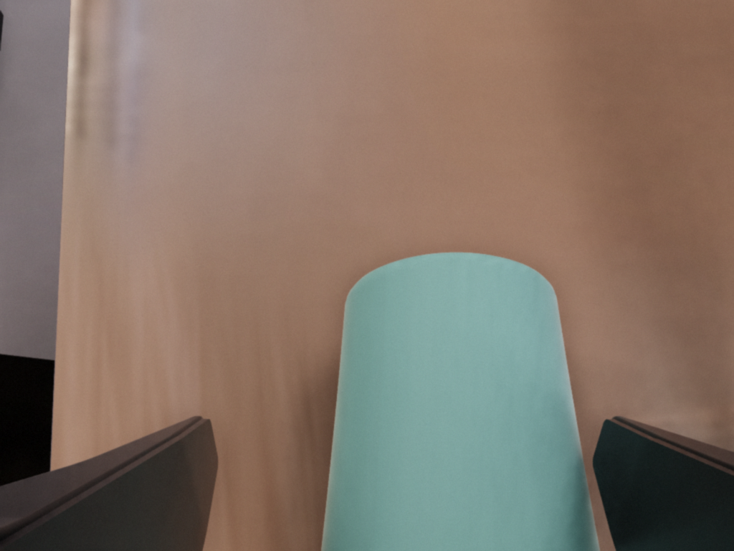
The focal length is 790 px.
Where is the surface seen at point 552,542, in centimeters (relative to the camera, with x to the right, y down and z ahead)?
(2.6, 3.8, 11.2)

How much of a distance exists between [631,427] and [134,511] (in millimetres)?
70

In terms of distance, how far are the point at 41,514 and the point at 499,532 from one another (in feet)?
0.215

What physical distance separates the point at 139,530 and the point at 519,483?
0.179 feet

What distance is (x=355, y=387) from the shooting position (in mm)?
131

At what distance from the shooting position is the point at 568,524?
116mm

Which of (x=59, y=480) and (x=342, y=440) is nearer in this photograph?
(x=59, y=480)

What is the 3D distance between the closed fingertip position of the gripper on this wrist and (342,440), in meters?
0.011

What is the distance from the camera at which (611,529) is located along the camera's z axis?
0.121m

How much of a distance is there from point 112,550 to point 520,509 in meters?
0.058

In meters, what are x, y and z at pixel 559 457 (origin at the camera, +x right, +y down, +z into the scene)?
(0.030, 0.028, 0.121)

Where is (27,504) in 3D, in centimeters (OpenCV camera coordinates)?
(-3.0, 2.0, 6.9)

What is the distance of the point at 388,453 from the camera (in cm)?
12.0

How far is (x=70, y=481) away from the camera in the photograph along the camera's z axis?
0.255ft

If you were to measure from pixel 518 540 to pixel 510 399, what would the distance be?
0.069ft

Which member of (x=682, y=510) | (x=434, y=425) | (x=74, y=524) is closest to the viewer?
(x=74, y=524)

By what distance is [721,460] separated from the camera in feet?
0.290

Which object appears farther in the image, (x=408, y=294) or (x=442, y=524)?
(x=408, y=294)

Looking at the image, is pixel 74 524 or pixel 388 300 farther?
pixel 388 300

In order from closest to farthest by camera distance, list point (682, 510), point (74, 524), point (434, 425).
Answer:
point (74, 524), point (682, 510), point (434, 425)

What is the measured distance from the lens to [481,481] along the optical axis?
114 mm

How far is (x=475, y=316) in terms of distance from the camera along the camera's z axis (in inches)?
5.03

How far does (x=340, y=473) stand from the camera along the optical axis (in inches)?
4.99

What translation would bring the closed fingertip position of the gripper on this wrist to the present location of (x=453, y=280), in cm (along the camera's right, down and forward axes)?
(0.8, -2.5, 0.3)

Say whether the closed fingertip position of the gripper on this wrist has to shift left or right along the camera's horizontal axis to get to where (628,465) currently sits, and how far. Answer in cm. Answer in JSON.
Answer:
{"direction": "right", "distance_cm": 3.1}

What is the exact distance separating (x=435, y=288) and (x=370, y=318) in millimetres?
13
